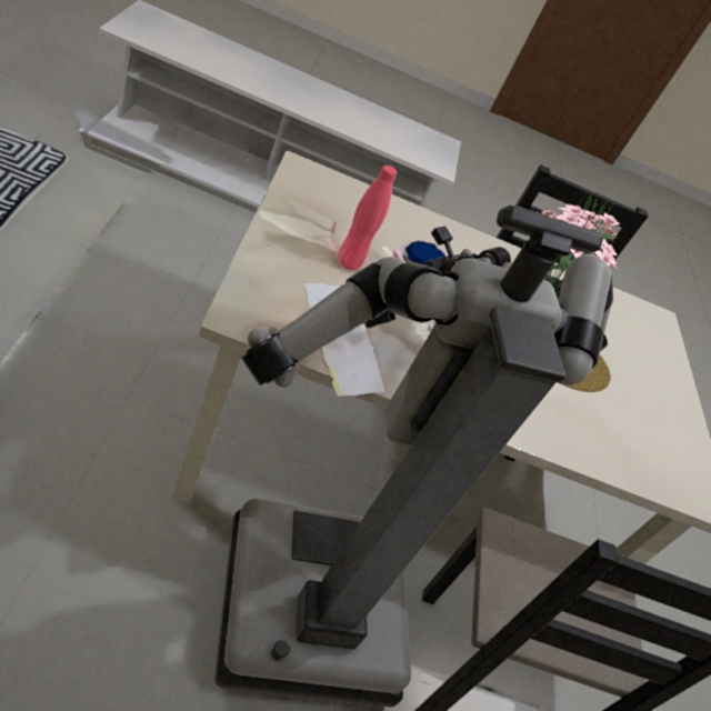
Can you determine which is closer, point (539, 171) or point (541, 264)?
point (541, 264)

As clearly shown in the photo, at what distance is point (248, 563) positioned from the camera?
1.879m

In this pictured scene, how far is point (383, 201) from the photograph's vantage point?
1788 millimetres

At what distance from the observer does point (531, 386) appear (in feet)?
3.789

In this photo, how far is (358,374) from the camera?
1.672 m

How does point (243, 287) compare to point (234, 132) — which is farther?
point (234, 132)

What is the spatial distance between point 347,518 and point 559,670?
687 millimetres

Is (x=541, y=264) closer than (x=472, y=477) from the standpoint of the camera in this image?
Yes

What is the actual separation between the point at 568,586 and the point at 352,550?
0.467 metres

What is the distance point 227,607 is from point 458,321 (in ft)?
3.505

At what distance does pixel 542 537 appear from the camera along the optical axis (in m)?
1.922

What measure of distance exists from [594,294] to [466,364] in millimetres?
274

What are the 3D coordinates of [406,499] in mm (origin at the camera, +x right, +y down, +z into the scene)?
(95, 271, 1379)

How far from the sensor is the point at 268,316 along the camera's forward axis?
1.708m

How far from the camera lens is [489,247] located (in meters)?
2.270

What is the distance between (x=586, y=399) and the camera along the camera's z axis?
1913 millimetres

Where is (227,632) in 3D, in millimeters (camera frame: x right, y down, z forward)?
(-320, 692, 1827)

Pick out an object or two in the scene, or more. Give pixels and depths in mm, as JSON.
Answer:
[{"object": "pink flowers", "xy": [571, 209], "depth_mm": 1832}, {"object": "dining chair", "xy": [578, 633], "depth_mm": 1511}, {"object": "pink bottle", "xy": [352, 260], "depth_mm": 1903}]
